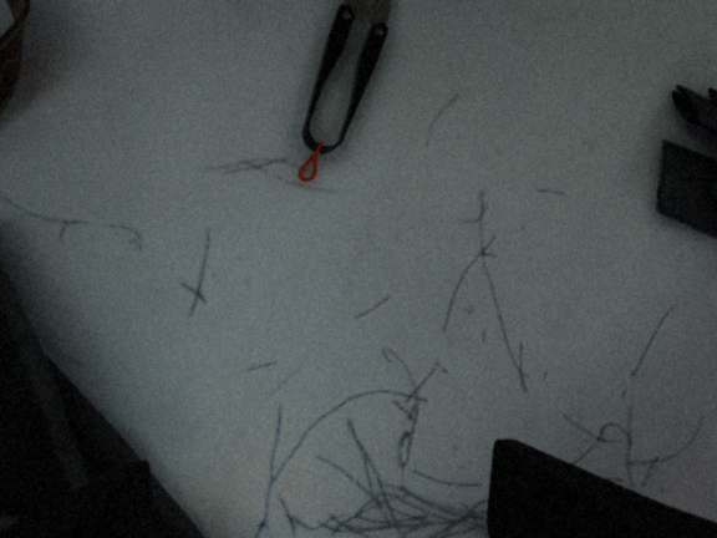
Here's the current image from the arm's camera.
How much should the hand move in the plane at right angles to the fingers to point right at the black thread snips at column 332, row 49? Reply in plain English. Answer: In the plane perpendicular to the gripper's axis, the tool must move to align with the black thread snips at column 332, row 49 by 1.0 centimeters to the right and 4.6 centimeters up.
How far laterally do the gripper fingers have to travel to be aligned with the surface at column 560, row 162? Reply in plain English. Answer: The lateral move that lines the hand up with the surface at column 560, row 162 is 13.0 centimeters to the right.
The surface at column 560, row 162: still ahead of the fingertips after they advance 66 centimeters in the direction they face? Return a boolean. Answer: false
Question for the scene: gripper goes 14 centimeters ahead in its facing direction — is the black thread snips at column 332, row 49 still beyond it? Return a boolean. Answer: true
